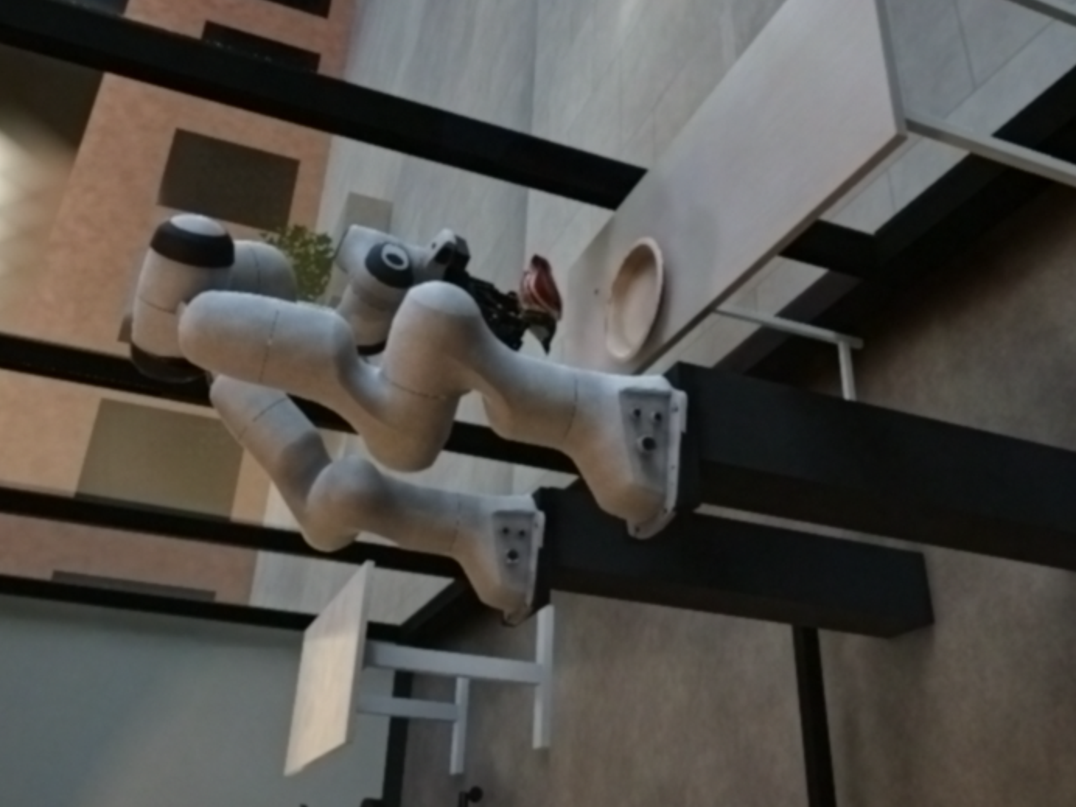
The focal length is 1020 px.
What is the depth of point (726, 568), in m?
1.852
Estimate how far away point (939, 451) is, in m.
1.490
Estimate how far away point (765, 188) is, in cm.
143.9
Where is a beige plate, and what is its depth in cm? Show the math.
Location: (633, 289)
Edge pixels: (620, 362), (651, 238)
Size in pixels = sqrt((651 - 620)**2 + (362 - 238)**2) = 128 px
Physical size ~ 21.8 cm
Distance from the camera = focal length * physical size / size in pixels = 1020 * 21.8 / 128 = 173.7 cm
